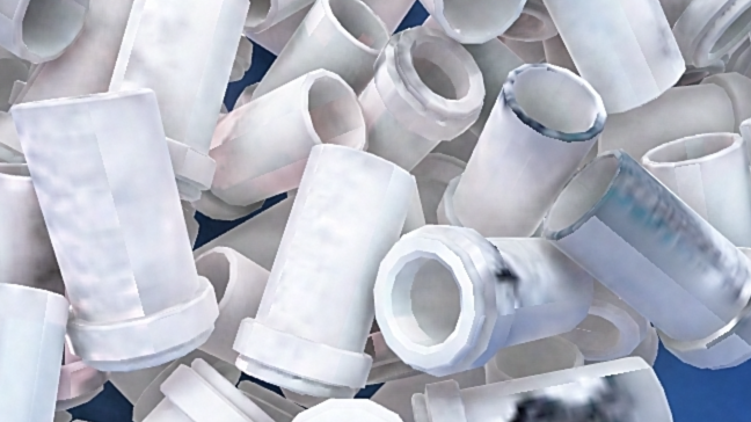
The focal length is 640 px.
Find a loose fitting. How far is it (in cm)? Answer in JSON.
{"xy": [124, 296], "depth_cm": 11.9}
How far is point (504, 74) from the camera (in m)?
0.18
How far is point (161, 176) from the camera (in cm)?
11.9
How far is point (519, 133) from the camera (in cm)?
13.8
